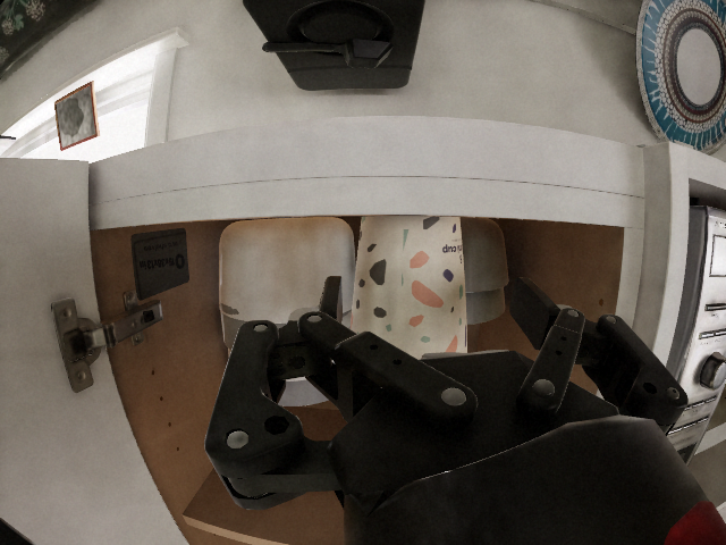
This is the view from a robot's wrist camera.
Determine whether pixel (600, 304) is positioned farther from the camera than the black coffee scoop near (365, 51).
No.
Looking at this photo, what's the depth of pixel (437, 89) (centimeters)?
Approx. 45.6 cm.
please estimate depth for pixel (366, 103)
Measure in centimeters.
Approx. 47.1 cm.
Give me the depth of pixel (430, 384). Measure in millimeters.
Approx. 72 mm.
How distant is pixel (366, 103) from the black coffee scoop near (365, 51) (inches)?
Approx. 6.9 in.
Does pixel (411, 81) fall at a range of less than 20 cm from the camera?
No.
